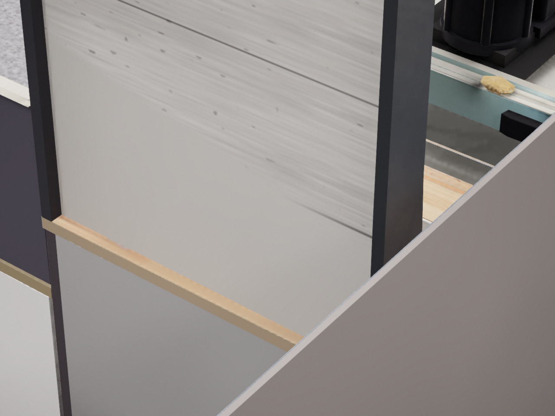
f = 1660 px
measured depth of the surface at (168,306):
1.34 m
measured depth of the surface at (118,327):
1.40 m
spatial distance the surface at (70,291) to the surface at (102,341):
0.05 m
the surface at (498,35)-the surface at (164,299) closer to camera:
the surface at (164,299)
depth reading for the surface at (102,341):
1.43 m
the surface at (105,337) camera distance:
1.42 m
